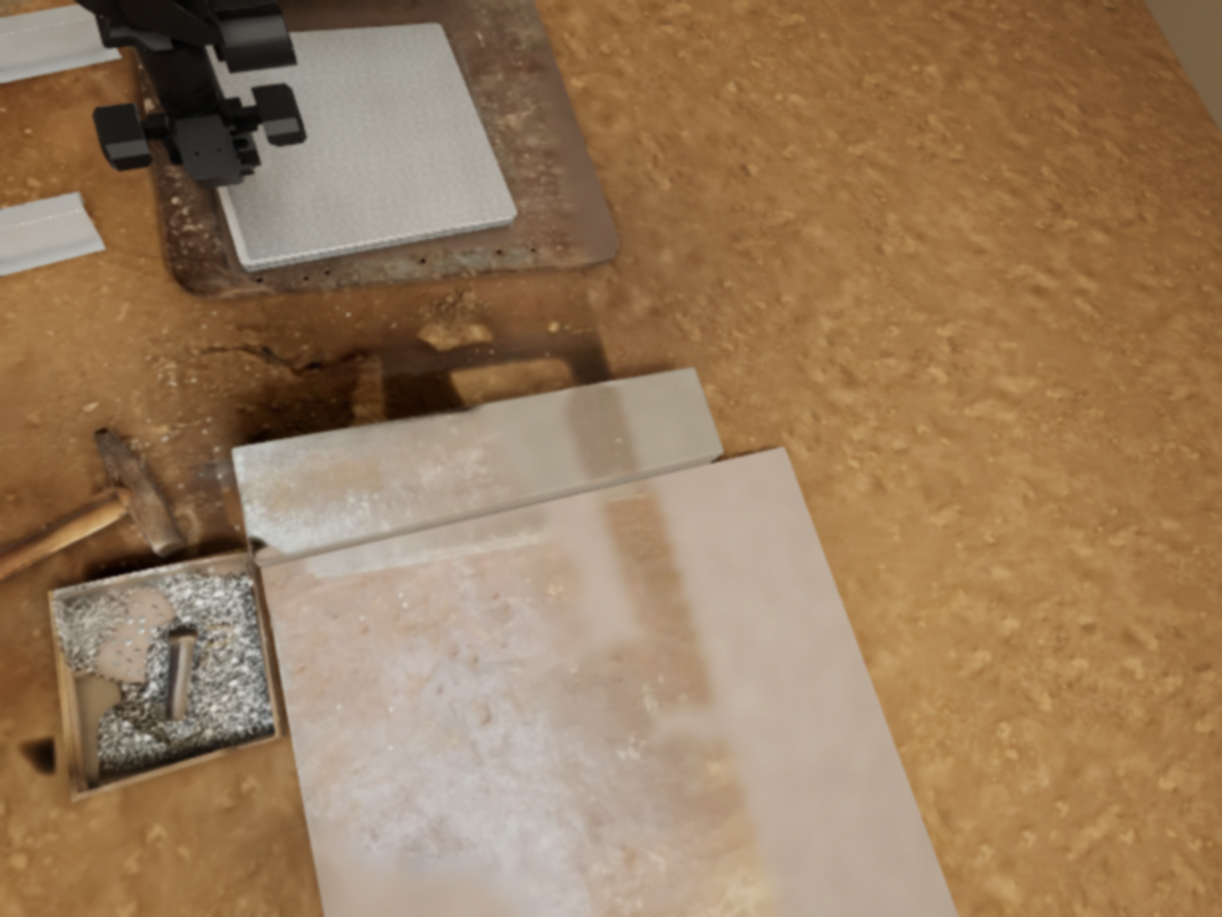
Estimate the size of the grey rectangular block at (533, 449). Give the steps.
Actual span ≈ 51.4 cm
Edges: (241, 508), (711, 414)
Span in pixels = √((711 − 241)² + (508 − 414)²) = 479 px
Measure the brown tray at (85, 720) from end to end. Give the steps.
Actual span ≈ 18.3 cm
Edges: (139, 571), (182, 768)
Span in pixels = √((182 − 139)² + (768 − 571)²) = 202 px
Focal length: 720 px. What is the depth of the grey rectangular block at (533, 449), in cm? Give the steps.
Distance from the camera = focal length × actual span ÷ span in pixels = 720 × 51.4 ÷ 479 = 77.3 cm
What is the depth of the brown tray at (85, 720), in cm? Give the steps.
Distance from the camera = focal length × actual span ÷ span in pixels = 720 × 18.3 ÷ 202 = 65.2 cm
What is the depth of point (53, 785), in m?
0.62
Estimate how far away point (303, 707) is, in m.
0.68
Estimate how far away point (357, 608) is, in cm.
72.0
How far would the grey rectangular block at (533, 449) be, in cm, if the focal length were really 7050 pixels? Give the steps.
Distance from the camera = focal length × actual span ÷ span in pixels = 7050 × 51.4 ÷ 479 = 756.5 cm
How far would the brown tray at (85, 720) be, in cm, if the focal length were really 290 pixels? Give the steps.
Distance from the camera = focal length × actual span ÷ span in pixels = 290 × 18.3 ÷ 202 = 26.3 cm
